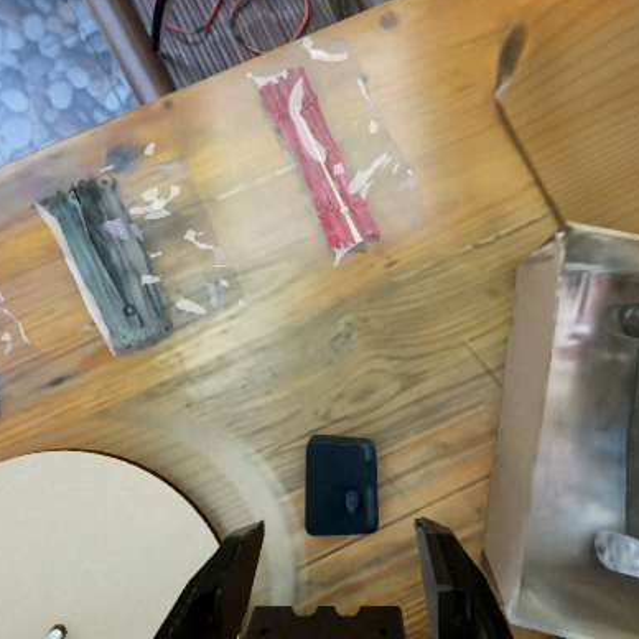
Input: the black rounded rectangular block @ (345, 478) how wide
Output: It's about 4.5 cm across.
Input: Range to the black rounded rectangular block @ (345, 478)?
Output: Approximately 20.0 cm.
